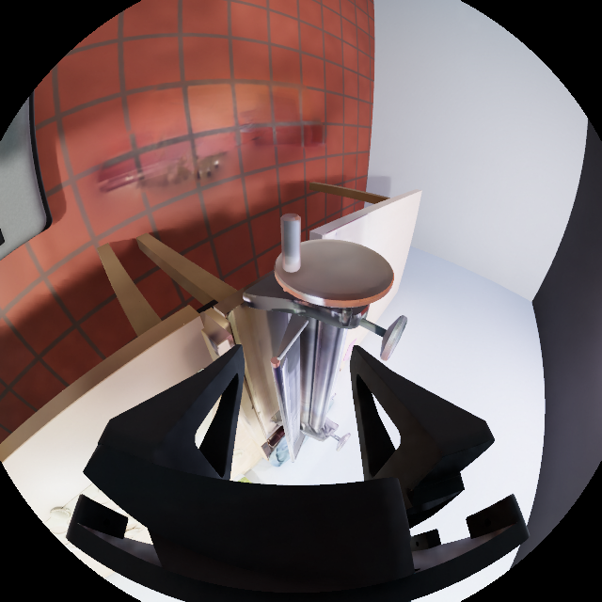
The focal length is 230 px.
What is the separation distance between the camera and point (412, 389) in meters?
0.065

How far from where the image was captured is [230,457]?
84 mm

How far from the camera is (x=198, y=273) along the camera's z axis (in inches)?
20.03

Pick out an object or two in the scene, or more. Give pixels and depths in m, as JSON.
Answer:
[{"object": "steel dough sheeter machine", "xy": [306, 377], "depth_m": 0.467}]

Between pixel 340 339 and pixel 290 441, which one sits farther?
pixel 290 441

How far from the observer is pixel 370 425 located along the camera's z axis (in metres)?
0.089

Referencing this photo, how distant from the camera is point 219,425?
88 mm

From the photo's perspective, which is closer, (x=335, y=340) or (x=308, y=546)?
(x=308, y=546)

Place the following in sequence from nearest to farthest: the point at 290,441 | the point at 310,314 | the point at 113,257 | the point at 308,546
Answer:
the point at 308,546, the point at 310,314, the point at 290,441, the point at 113,257

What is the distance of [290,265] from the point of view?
0.917 feet

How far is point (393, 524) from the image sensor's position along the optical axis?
0.99 inches

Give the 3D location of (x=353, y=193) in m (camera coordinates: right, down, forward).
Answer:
(0.305, -0.629, 1.250)

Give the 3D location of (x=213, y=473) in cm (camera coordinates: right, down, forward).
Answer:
(-3.1, 6.2, 6.4)

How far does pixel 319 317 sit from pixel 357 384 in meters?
0.227

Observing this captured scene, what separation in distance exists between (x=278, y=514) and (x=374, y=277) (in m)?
0.284

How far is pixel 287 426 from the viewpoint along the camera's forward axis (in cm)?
37.5

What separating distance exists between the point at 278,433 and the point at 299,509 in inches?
30.06

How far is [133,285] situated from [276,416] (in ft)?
1.747
